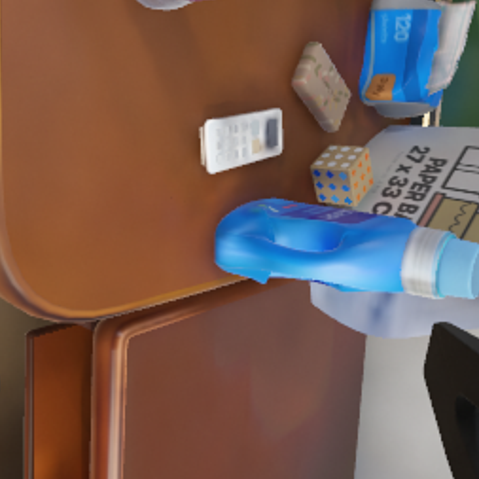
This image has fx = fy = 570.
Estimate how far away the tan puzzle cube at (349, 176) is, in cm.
71.2
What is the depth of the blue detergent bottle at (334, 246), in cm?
52.2
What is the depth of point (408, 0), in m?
0.73
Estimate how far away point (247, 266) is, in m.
0.55
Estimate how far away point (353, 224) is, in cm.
53.1
